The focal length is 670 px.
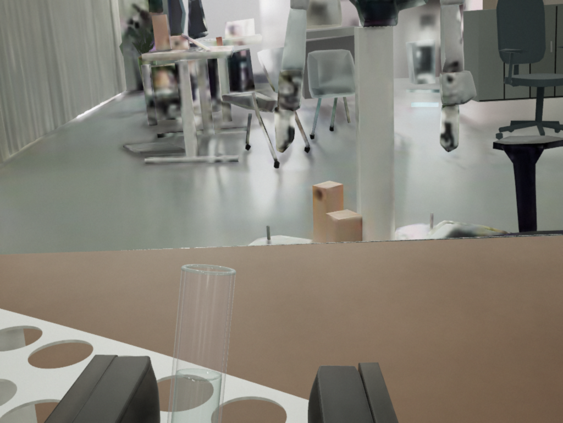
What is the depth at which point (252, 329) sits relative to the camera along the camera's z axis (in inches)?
19.00

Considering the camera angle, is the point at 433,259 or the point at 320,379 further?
the point at 433,259

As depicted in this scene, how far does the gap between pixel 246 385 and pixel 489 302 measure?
13.28 inches

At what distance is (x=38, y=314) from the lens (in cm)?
52.0

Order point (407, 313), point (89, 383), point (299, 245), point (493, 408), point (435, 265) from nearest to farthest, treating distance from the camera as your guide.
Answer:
point (89, 383) < point (493, 408) < point (407, 313) < point (435, 265) < point (299, 245)

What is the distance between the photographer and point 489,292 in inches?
21.02

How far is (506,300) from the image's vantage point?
20.37 inches

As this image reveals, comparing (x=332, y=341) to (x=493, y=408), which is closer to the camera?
(x=493, y=408)

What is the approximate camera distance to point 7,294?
561 millimetres

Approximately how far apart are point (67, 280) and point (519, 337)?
0.38m

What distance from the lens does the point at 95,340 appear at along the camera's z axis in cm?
25.9

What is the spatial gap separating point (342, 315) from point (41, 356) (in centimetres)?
21.5

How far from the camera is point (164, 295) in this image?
21.60 inches

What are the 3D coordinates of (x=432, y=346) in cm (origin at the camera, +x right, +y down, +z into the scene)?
(10.2, 9.1, 44.9)

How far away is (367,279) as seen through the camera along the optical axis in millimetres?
568

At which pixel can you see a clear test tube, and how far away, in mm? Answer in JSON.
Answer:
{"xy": [204, 398], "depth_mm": 175}

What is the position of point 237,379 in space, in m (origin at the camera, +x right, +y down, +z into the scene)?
(-0.015, 0.057, 0.228)

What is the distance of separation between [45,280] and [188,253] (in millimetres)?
133
